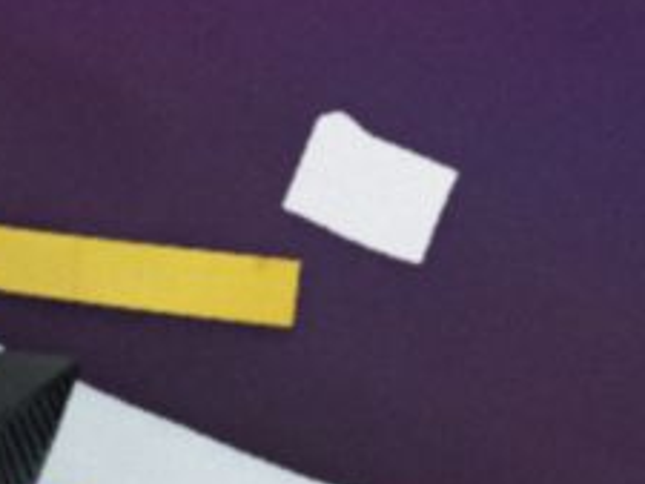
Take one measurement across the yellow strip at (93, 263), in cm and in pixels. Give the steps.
Real size: about 2.6 cm
Edges: (89, 303), (97, 237)
Size in pixels = sqrt((97 - 89)^2 + (303 - 237)^2) = 66 px
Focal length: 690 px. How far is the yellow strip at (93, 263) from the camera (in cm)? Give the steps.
Distance from the camera = focal length * real size / size in pixels = 690 * 2.6 / 66 = 27.2 cm
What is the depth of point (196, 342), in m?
0.259
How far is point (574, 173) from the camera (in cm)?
27.4
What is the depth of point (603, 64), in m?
0.275
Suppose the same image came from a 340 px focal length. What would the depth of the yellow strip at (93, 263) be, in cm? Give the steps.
Distance from the camera = focal length * real size / size in pixels = 340 * 2.6 / 66 = 13.4 cm
